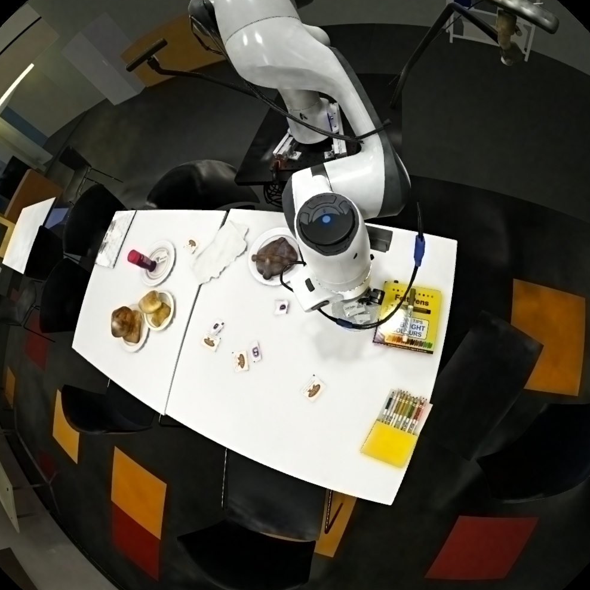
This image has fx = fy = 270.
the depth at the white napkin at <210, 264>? 89.1 centimeters
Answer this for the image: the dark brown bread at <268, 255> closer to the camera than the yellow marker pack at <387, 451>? no
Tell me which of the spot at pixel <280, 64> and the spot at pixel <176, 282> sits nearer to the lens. the spot at pixel <280, 64>
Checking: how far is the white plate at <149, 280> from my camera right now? 95.5 centimeters
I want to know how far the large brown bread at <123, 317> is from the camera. 85.3 centimeters
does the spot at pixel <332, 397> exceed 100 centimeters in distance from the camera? no
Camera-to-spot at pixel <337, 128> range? 80.7 centimeters
